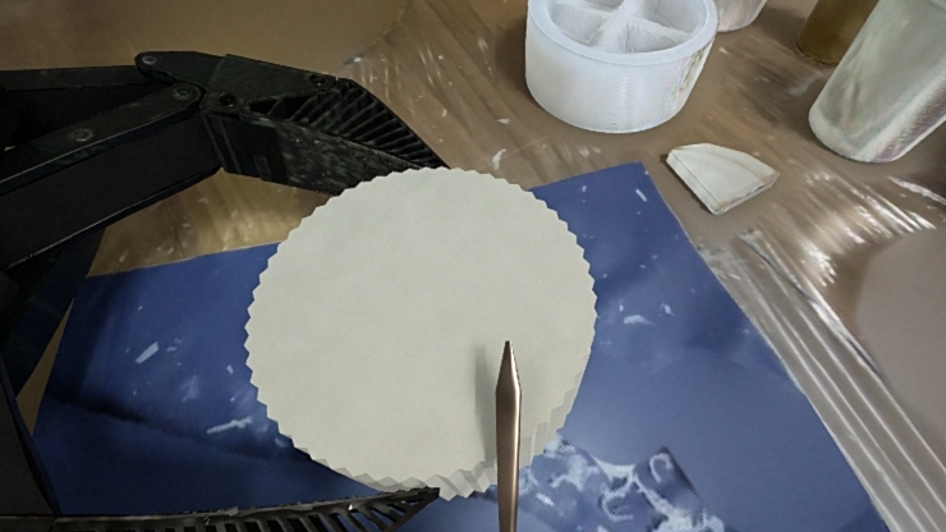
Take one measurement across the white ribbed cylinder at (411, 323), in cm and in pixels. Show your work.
Real size ≈ 8.4 cm
Endpoints: (264, 270), (579, 385)
Size in the image = √((579 − 264)² + (385 − 270)²) = 335 px
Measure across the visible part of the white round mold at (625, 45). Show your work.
Real size ≈ 8.6 cm
Endpoints: (525, 39), (709, 51)
Size in the image = √((709 − 525)² + (51 − 39)²) = 184 px
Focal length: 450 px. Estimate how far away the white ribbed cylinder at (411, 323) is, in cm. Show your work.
Depth = focal length × real size / size in the image = 450 × 8.4 / 335 = 11.3 cm
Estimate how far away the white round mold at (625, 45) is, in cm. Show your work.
Depth = focal length × real size / size in the image = 450 × 8.6 / 184 = 21.0 cm
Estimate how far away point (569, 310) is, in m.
0.110
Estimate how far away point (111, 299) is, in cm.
17.7
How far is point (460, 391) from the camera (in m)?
0.100
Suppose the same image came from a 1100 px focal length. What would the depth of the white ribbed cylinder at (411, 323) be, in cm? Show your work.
Depth = focal length × real size / size in the image = 1100 × 8.4 / 335 = 27.6 cm
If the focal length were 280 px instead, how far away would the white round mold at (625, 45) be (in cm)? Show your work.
Depth = focal length × real size / size in the image = 280 × 8.6 / 184 = 13.1 cm
